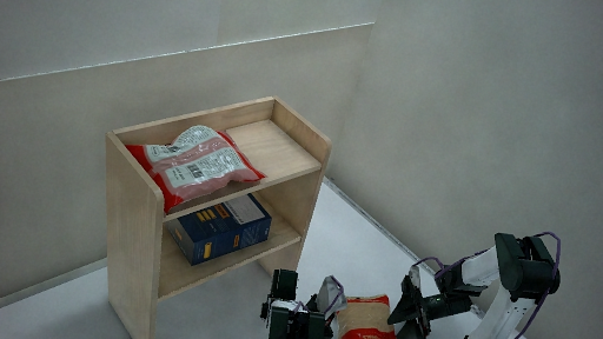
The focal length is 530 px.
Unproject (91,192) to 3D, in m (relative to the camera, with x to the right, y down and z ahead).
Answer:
(-0.477, 0.052, 1.209)

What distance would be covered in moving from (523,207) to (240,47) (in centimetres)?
79.5

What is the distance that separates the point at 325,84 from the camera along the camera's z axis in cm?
155.3

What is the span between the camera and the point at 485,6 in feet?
4.147

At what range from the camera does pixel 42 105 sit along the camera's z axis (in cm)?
101.3

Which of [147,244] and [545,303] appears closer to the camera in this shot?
[147,244]

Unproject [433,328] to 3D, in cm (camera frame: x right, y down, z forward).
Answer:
(34.4, 41.5, 138.7)

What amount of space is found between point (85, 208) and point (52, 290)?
214 mm

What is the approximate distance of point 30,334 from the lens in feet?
3.786

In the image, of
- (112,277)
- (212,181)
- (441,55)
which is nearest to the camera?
(212,181)

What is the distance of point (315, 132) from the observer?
3.697 feet

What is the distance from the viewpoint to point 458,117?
1.400 meters

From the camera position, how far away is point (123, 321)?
3.990 ft

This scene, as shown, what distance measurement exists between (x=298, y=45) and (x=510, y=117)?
556 mm

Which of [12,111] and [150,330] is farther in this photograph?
[150,330]

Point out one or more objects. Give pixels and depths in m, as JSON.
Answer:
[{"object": "red pasta bag", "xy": [179, 166], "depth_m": 0.961}]

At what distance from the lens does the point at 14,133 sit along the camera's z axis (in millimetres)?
1008

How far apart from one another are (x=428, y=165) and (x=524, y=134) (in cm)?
31.0
